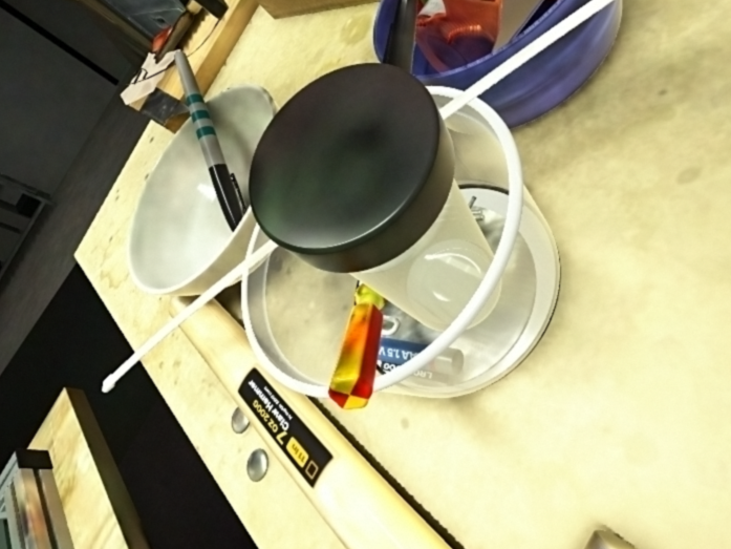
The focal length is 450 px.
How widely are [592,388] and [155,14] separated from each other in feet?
6.88

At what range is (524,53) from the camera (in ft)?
0.45

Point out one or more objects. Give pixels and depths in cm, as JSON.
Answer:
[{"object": "clear plastic container", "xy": [518, 295], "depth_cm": 14.0}, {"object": "white stick", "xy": [588, 8], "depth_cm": 12.9}]

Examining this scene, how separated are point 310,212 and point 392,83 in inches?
1.35

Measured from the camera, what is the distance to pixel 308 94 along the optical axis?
11.0 centimetres

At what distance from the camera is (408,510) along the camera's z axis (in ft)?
0.53

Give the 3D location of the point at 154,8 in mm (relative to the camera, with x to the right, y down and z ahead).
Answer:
(-790, -994, 1703)

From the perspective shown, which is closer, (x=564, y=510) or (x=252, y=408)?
(x=564, y=510)

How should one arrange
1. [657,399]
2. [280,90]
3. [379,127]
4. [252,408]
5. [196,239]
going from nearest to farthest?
[379,127] → [657,399] → [252,408] → [196,239] → [280,90]

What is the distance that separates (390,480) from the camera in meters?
0.18

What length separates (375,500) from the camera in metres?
0.16

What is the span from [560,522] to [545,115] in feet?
0.54

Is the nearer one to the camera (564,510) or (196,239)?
(564,510)

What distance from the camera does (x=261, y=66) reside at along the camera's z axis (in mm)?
397

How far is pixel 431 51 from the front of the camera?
0.22 m

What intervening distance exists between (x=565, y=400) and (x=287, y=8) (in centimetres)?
37.9

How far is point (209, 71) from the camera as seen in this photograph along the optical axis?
17.46 inches

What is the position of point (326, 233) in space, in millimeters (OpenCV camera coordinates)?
(-8, -9, 94)
